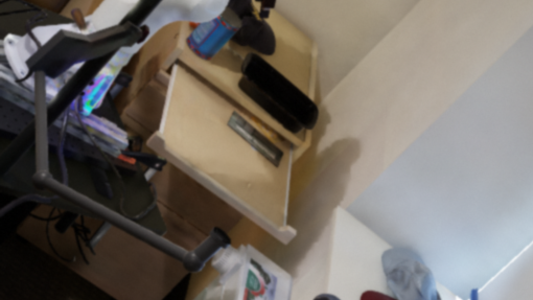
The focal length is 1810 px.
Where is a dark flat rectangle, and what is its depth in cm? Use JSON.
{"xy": [235, 123], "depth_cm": 415.9}
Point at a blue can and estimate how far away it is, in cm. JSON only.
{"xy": [218, 28], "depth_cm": 413.6}
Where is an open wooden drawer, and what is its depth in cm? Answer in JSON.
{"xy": [197, 155], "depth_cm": 393.8}
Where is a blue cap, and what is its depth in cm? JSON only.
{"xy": [404, 284], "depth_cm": 394.2}
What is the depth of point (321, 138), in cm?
458.5
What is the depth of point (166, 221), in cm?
438.0
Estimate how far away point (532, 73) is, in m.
3.880
